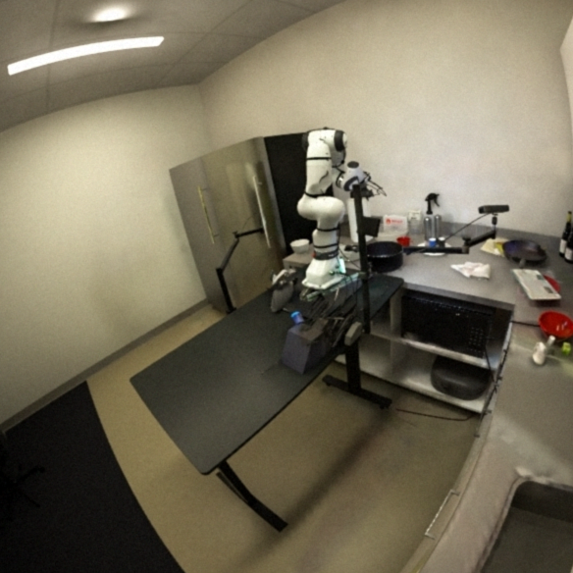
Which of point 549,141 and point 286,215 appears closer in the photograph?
point 549,141

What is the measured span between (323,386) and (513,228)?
5.797 ft

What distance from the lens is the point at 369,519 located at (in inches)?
43.26

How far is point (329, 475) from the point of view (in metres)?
1.40

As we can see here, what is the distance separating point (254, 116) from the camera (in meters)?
2.54

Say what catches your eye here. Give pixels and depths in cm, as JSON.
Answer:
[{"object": "red bowl", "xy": [565, 324], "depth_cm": 73.5}, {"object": "dark grey box", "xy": [305, 357], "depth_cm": 90.7}, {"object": "flat white board", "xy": [532, 285], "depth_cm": 98.2}]

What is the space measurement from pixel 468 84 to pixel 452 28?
1.307 ft

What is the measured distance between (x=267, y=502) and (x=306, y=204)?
1.60 metres

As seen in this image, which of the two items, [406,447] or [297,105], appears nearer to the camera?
[406,447]

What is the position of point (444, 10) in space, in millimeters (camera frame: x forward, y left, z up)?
(999, -996, 1723)

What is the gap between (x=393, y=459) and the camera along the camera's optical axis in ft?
4.56

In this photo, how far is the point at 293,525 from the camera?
115.3cm

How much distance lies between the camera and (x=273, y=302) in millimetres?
1287

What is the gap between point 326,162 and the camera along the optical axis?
1.15 m

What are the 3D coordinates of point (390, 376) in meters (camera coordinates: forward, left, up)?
(1.830, -0.712, -0.618)

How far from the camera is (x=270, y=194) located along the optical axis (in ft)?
6.22

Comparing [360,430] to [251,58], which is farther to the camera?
[251,58]

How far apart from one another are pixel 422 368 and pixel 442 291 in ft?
2.65
